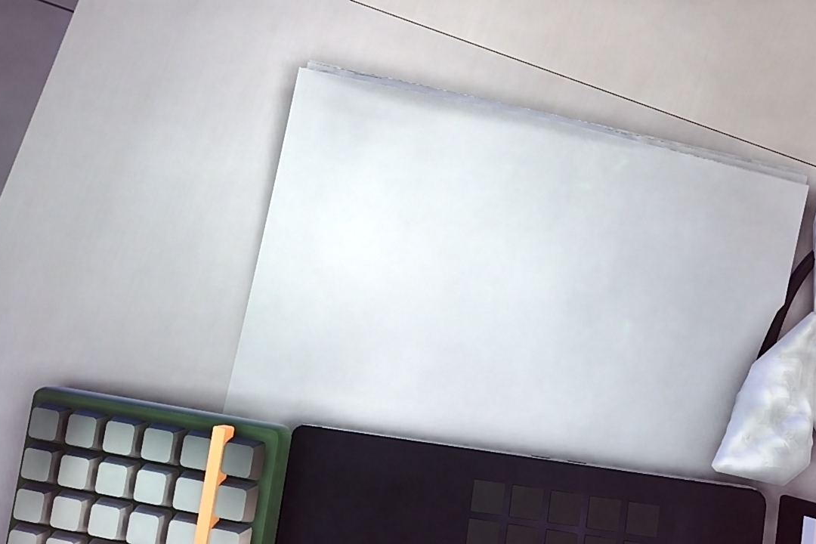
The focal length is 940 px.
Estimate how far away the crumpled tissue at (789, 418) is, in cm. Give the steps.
True size ≈ 4.5 cm
Edges: (749, 372), (812, 444)
Size in the image = √((812 - 749)² + (444 - 372)²) = 96 px
Distance from the camera = focal length · true size / size in the image = 940 · 4.5 / 96 = 44.1 cm
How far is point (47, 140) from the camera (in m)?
0.486
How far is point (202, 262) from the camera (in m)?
0.483
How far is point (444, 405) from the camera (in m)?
0.480
